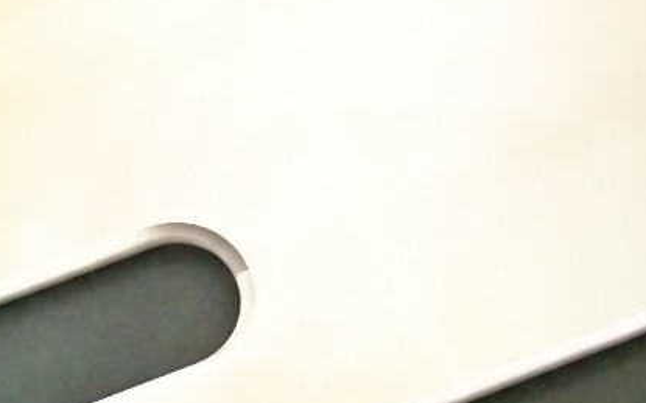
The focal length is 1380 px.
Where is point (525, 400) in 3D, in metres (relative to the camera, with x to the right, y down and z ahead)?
(0.033, 0.033, 0.228)

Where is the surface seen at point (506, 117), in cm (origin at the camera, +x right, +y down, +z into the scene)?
(3.2, -1.5, 24.4)

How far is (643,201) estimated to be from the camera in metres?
0.236

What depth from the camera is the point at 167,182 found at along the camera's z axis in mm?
240

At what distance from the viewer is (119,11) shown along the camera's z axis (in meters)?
0.255

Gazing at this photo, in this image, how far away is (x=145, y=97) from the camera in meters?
0.247

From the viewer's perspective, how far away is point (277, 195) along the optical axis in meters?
0.239

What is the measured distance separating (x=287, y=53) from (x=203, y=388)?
0.064m

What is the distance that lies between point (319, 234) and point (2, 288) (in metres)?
0.055

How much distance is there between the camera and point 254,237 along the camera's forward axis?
0.773ft

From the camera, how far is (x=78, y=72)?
0.250m

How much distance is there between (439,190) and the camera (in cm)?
23.8

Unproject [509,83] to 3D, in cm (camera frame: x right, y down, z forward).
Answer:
(3.3, -2.1, 24.6)

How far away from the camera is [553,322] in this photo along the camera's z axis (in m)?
0.228
